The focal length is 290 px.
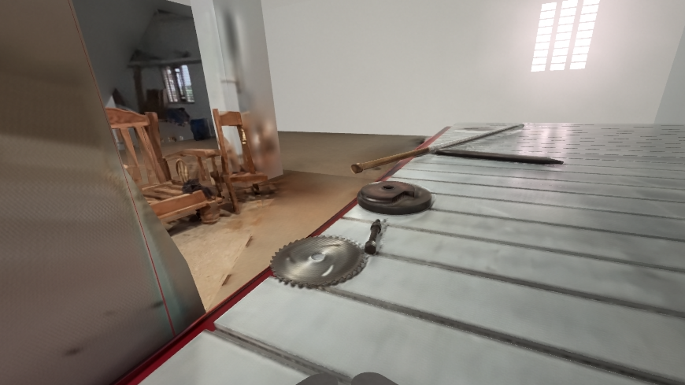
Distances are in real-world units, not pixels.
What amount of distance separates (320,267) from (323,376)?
0.620ft

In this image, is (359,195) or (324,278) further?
(359,195)

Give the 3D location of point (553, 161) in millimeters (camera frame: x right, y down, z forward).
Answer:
(552, -82, 748)

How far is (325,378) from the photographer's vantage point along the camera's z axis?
0.502 ft

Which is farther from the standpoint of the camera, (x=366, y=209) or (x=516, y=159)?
(x=516, y=159)

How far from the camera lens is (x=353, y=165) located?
76.4 cm

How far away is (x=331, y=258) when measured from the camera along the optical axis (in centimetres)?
36.0

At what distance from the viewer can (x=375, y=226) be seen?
1.381 feet

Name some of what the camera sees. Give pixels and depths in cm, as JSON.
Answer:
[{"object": "silver saw blade", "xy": [341, 253], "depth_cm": 37.1}, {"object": "long dark bar", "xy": [508, 157], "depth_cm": 80.9}, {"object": "brown cam disc", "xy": [376, 190], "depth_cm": 53.4}, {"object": "dark round disc", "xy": [401, 206], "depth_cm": 48.7}, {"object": "long light-brown rod", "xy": [359, 168], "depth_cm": 76.2}]

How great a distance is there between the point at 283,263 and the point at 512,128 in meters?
1.439

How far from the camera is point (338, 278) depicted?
320 millimetres

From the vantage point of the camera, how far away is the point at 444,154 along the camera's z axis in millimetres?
922

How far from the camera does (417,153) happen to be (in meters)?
0.929

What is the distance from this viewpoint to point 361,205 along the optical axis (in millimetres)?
530

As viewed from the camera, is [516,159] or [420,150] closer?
[516,159]

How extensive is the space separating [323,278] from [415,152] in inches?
27.08

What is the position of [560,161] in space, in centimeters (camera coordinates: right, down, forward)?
(56.6, -8.0, 74.1)

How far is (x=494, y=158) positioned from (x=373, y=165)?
0.357 meters
